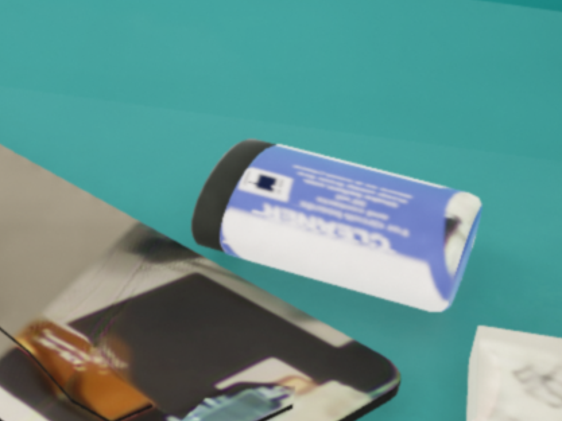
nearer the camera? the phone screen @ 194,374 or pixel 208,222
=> The phone screen @ 194,374
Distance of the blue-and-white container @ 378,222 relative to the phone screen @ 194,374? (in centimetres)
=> 5.5 cm
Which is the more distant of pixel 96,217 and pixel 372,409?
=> Pixel 96,217
